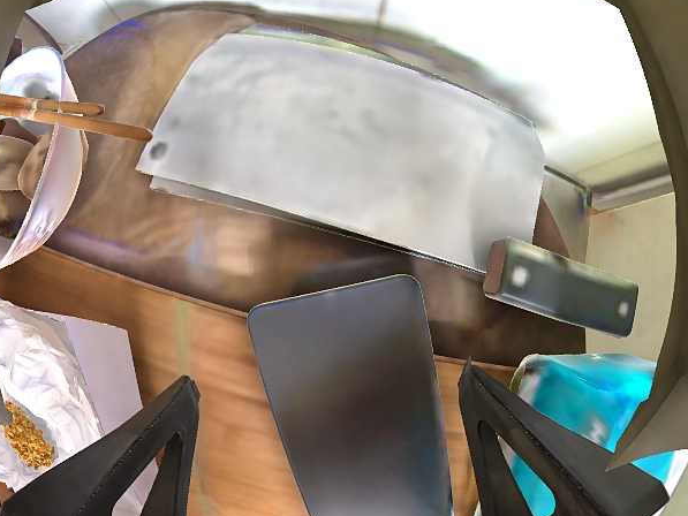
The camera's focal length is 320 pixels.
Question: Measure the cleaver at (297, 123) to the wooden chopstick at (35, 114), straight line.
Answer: 13.4 centimeters

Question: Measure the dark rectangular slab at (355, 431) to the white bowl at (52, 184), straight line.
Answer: 17.9 centimeters

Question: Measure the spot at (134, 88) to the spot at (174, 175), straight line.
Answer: 8.1 centimeters

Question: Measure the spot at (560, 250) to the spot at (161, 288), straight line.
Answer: 22.8 centimeters

